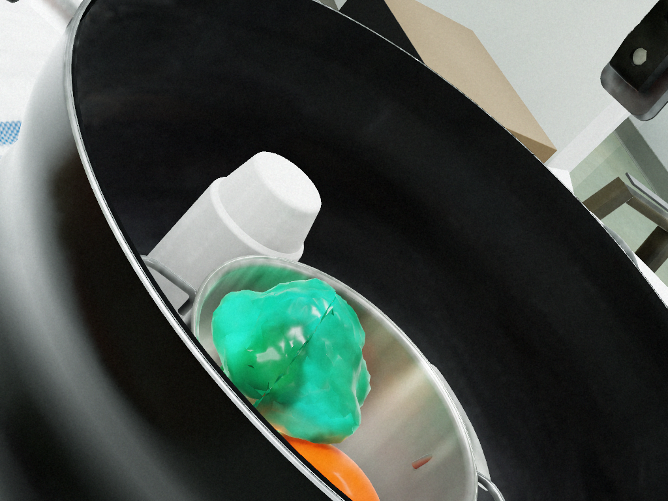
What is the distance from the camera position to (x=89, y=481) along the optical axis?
19.3 cm

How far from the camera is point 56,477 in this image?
7.76 inches

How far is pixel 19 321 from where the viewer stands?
205 millimetres

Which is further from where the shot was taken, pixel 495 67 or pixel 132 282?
pixel 495 67

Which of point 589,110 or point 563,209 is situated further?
point 589,110

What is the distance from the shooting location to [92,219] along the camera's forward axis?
0.18m

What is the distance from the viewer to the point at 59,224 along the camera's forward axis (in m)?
0.19

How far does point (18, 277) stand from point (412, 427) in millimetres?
132

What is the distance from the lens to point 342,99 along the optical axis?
37.1 cm

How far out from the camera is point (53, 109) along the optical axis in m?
0.20

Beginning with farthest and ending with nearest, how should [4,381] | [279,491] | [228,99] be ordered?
[228,99]
[4,381]
[279,491]

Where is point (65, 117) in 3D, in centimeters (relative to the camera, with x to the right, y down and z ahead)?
(-5.7, -2.8, 19.8)

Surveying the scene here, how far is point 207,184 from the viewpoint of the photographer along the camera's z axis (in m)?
0.38

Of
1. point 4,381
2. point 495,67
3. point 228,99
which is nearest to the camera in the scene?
point 4,381

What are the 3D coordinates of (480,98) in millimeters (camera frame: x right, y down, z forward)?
(297, -309, 1900)

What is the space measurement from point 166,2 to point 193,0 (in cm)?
1.3

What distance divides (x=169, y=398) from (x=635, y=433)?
0.22 metres

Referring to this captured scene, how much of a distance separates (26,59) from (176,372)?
0.831 ft

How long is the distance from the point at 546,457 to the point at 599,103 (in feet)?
5.70

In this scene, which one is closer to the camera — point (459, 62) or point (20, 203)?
point (20, 203)

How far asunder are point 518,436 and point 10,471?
0.750 ft

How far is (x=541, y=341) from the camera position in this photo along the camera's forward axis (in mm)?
377

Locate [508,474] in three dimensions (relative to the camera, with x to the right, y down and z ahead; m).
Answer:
(0.069, 0.089, 0.371)
